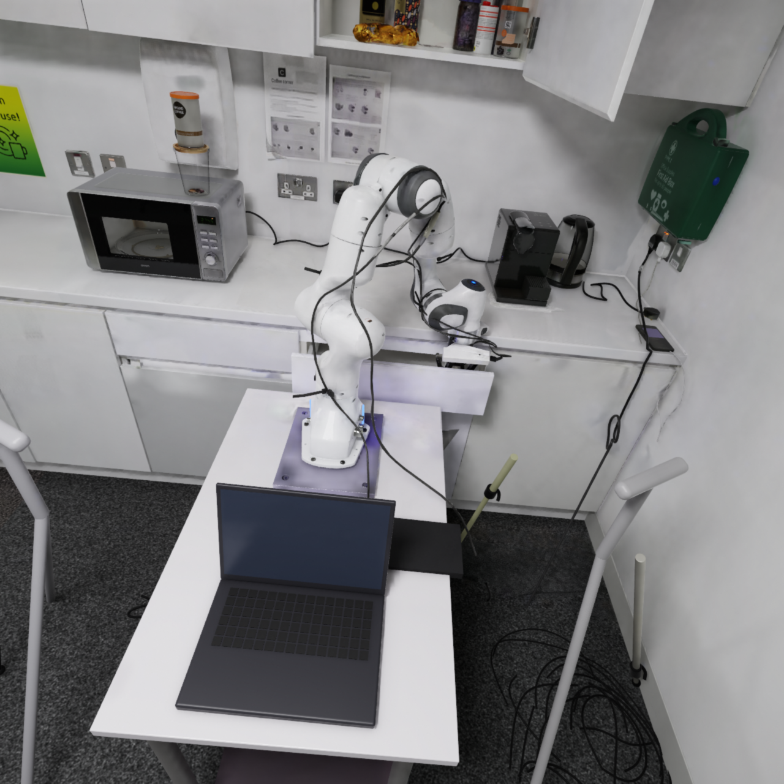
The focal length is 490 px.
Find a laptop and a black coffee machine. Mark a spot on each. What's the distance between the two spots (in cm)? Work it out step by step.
Laptop: at (327, 636), depth: about 90.5 cm
Black coffee machine: at (523, 234), depth: about 157.4 cm
Difference in the image plane: about 110.2 cm
Depth difference = 157.4 - 90.5 = 66.9 cm
Distance = sqrt(difference in the image plane^2 + depth difference^2) = sqrt(110.2^2 + 66.9^2) = 128.9 cm
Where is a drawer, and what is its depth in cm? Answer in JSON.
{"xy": [205, 338], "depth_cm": 155.0}
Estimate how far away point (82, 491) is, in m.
1.991
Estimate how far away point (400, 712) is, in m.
0.835
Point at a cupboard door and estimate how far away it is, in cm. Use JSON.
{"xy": [79, 383], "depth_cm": 168.0}
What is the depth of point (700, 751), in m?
1.306
